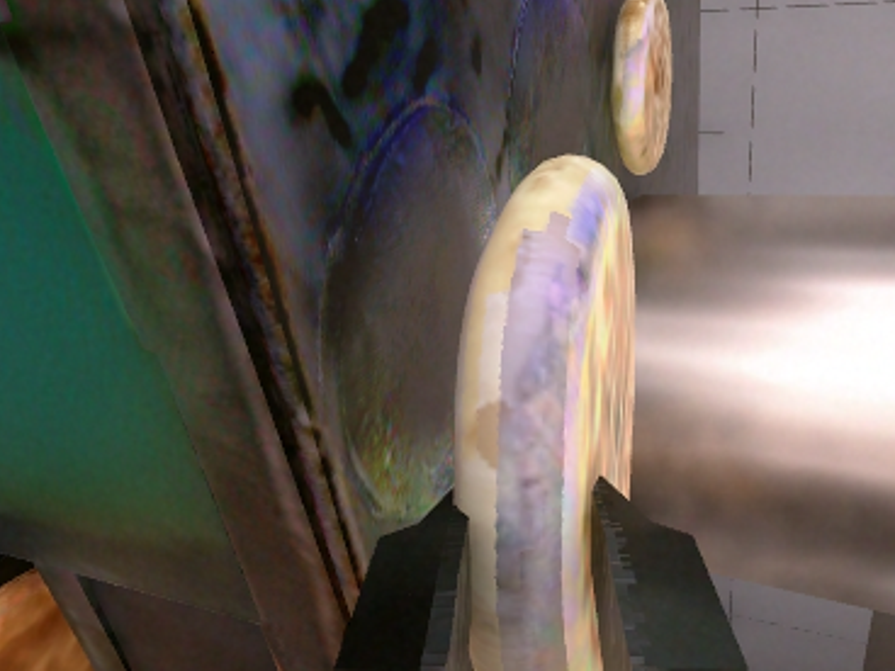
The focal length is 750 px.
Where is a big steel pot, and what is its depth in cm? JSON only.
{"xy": [830, 361], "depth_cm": 41.1}
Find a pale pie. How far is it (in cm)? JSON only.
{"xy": [531, 429], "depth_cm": 10.9}
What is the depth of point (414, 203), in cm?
23.8
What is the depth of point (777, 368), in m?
0.420
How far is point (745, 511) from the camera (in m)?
0.436
